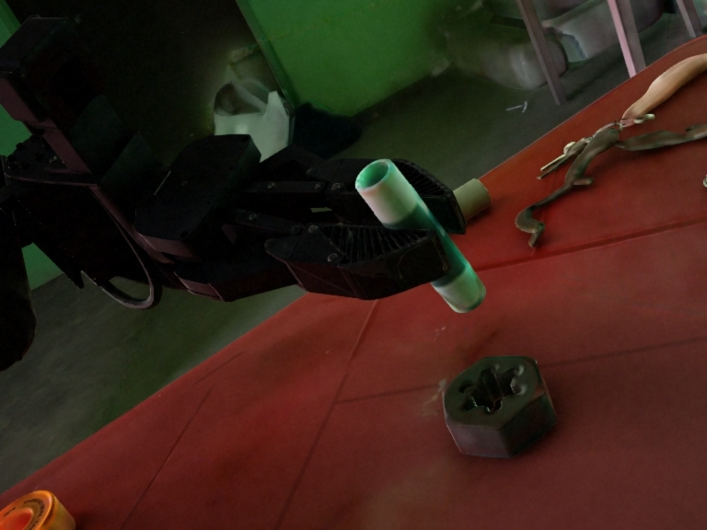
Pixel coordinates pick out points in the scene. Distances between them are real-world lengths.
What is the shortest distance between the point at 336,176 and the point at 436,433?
0.15 m

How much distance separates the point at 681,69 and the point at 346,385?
40.7cm

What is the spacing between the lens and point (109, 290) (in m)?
0.51

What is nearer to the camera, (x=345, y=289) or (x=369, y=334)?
(x=345, y=289)

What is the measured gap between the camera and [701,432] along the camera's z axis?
357 mm

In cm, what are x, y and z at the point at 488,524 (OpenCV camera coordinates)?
(6.3, 12.1, 36.7)

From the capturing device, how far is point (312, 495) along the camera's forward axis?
17.27 inches

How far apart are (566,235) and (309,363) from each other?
20.3 cm

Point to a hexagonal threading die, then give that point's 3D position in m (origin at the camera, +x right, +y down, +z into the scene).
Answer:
[523,426], at (0.085, 0.080, 0.392)

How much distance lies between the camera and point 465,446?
0.41 m

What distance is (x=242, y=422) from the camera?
1.751 feet

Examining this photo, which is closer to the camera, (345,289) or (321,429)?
(345,289)

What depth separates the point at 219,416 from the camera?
1.817 feet

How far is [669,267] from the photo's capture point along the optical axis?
0.47 metres

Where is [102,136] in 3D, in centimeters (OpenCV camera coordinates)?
(-13.3, -6.8, 41.6)

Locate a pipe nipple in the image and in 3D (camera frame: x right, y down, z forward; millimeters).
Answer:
(457, 293), at (51, 14, 383)

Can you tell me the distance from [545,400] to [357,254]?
125mm

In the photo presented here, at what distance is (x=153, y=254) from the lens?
1.444 feet

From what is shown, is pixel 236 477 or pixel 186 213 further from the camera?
pixel 236 477
